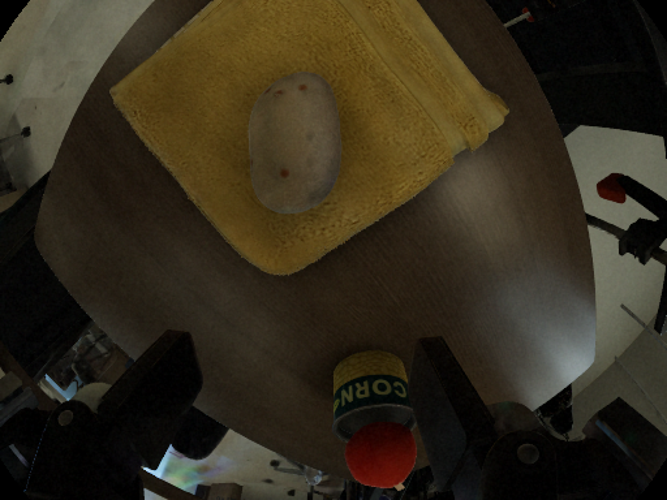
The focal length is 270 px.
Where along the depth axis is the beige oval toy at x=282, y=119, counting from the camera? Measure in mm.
88 millimeters
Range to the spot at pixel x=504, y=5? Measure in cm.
38.7 centimeters
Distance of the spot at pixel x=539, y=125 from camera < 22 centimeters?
yes
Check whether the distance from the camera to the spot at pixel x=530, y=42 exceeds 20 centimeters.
yes
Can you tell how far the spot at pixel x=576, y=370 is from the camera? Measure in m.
0.253 meters
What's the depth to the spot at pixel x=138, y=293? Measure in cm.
19.0 centimeters
